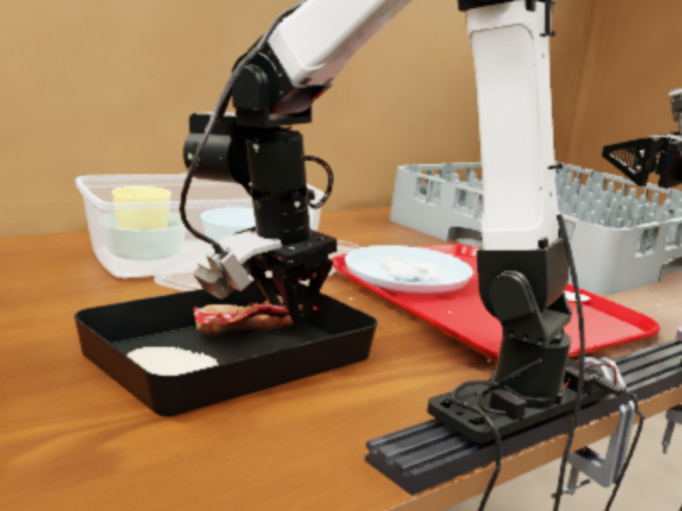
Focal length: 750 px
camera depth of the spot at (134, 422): 65.7 centimetres.
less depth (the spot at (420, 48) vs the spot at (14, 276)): The spot at (14, 276).
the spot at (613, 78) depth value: 175.0 centimetres.
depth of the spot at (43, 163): 114.8 centimetres.
